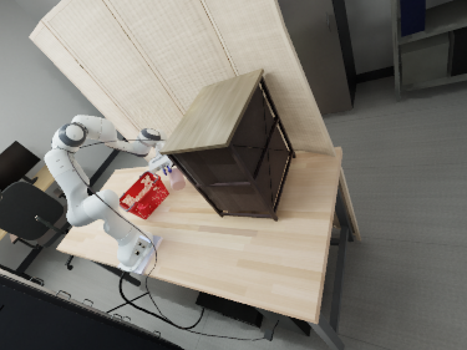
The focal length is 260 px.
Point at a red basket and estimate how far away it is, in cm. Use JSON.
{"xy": [133, 192], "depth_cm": 161.2}
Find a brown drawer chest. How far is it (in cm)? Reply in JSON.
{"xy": [239, 177], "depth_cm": 95.6}
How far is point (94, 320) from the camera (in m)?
1.197
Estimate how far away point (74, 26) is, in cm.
123.2
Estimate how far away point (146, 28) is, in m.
1.125
